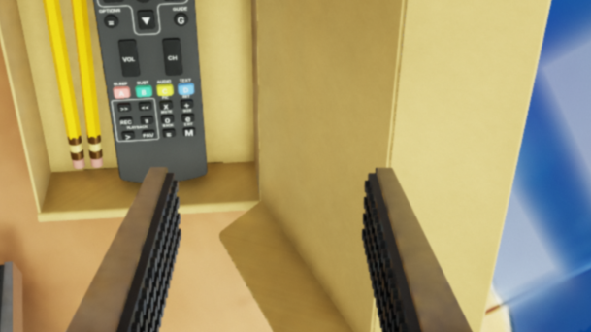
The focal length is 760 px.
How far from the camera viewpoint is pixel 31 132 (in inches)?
15.38

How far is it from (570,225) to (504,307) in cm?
7.7

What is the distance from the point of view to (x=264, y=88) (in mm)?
365

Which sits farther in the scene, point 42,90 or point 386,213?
point 42,90

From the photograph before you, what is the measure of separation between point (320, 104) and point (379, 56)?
2.26 inches

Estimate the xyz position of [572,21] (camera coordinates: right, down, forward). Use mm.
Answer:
(151, -79, 423)

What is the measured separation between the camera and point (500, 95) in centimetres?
23.1

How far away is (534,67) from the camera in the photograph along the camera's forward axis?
22.2 centimetres

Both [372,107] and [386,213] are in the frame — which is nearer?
[386,213]

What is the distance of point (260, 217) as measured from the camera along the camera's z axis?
1.291 ft

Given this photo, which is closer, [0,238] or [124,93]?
[124,93]

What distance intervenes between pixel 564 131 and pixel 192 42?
0.232 metres

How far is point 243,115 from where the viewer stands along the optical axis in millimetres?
428

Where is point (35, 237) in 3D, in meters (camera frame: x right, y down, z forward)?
(-0.158, 0.043, 0.460)

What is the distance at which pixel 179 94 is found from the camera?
39.4cm

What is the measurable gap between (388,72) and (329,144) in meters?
0.063

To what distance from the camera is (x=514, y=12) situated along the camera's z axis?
0.217 m
